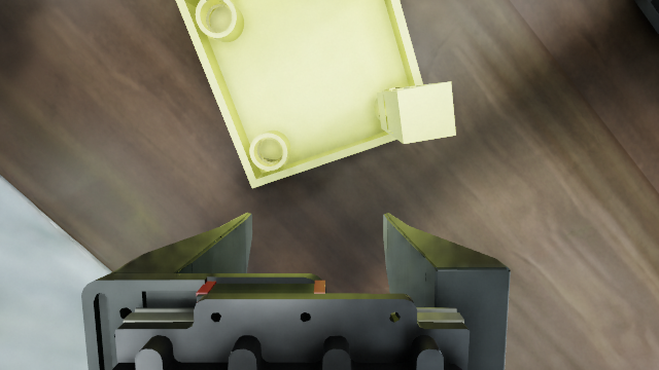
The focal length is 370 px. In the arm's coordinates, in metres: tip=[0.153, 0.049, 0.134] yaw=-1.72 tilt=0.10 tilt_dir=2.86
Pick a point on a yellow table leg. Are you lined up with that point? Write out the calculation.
Yellow table leg: pixel (396, 117)
Going straight down, the gripper lands at: (326, 171)
Offset right in the picture ≈ 0.044 m
Offset up in the picture ≈ 0.055 m
Picture right, in the arm's axes = (cos(yaw), sin(yaw)) = (cos(-1.72), sin(-1.72)) = (-0.149, -0.989)
Picture up, in the arm's axes = (-sin(yaw), cos(yaw)) = (0.989, -0.149)
Move = offset right × picture right + offset up × picture up = 0.044 × (-0.149, -0.989) + 0.055 × (0.989, -0.149) = (0.048, -0.052) m
Target = tip + move = (0.153, 0.049) + (0.048, -0.052) = (0.201, -0.003) m
Distance to move = √(0.048² + (-0.052)²) = 0.071 m
Lined up (within 0.02 m)? 0.071 ≥ 0.02, so no
